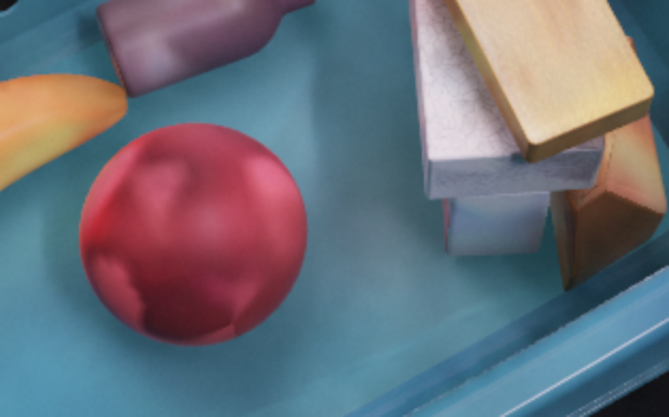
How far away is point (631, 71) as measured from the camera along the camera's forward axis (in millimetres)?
381

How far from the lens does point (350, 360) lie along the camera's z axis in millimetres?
437

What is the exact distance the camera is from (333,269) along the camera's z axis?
444 millimetres

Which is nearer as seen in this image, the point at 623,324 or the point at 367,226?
the point at 623,324

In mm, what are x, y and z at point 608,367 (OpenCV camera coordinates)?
(39, 23, 304)

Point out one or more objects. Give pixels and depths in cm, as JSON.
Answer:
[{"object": "toy bottle", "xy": [194, 9], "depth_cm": 44.2}]

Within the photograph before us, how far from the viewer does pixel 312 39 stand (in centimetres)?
46.3

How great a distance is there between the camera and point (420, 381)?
43.5 cm

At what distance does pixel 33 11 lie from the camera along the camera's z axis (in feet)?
1.498

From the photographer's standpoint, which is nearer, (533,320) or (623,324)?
(623,324)

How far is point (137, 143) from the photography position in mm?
414

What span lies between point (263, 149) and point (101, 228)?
3.5 centimetres

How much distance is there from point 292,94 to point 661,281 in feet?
0.540

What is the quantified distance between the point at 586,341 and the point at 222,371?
14.6 centimetres

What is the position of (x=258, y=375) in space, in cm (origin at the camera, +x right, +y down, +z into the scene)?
(-1.6, 3.4, 43.7)

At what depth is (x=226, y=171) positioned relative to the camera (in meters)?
0.405

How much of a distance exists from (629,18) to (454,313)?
0.077 m
